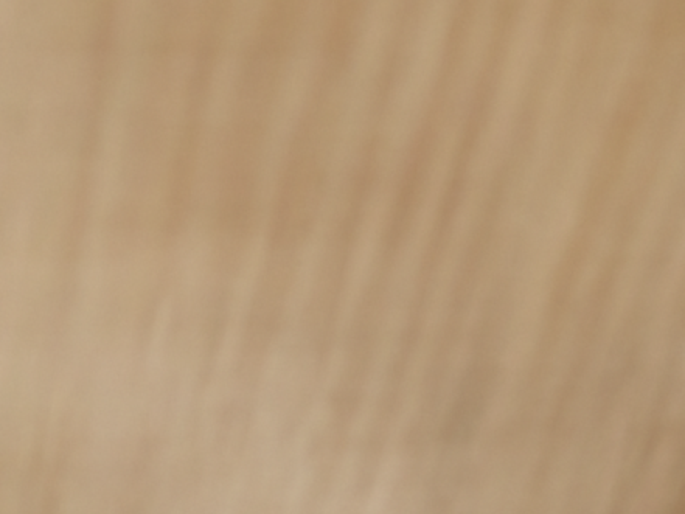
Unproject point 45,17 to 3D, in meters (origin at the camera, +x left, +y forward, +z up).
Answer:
(0.019, 0.113, 0.015)

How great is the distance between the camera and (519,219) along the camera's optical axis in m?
0.121

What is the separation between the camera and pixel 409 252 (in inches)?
4.81

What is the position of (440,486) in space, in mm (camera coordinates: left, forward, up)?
(-7, 132, -17)

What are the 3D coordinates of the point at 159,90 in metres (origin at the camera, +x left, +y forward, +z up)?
(0.012, 0.115, 0.011)

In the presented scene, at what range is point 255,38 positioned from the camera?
11.4 cm

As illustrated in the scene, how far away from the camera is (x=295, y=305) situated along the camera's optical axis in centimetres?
12.4

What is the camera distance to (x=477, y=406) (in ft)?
0.421

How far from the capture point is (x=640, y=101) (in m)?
0.118

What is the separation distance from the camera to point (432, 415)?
12.9cm

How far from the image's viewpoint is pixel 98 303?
123 mm

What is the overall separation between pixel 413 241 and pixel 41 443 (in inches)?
1.21

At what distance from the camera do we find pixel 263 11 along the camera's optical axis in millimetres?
113
